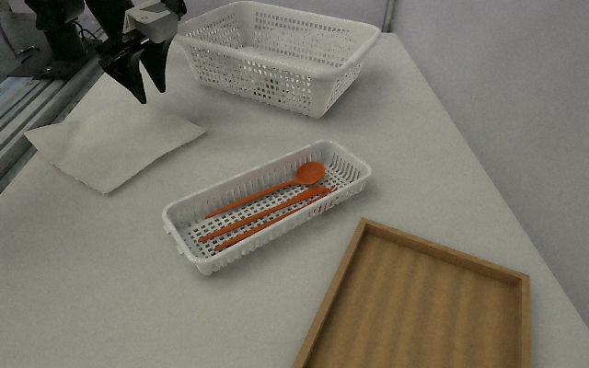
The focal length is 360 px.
<question>Next, the distance between the surface at (160, 26) and the orange knife located at (308, 192).</question>
<answer>288 millimetres.</answer>
<question>Next, the distance between the small white tray located at (184, 203) and the large white basket located at (329, 83).</question>
<answer>308 millimetres.</answer>
<question>Next, the distance between the wooden tray located at (309, 346) and the surface at (307, 229).</question>
<answer>163 millimetres.</answer>
<question>Next, the distance between the white napkin located at (94, 146) and the orange spoon located at (308, 173).</question>
<answer>344 millimetres.</answer>
<question>Next, the distance between the surface at (231, 33) and the surface at (567, 197).</question>
<answer>702 millimetres.</answer>
<question>Next, the distance between the surface at (381, 281) and the surface at (305, 98).</question>
<answer>355 millimetres.</answer>
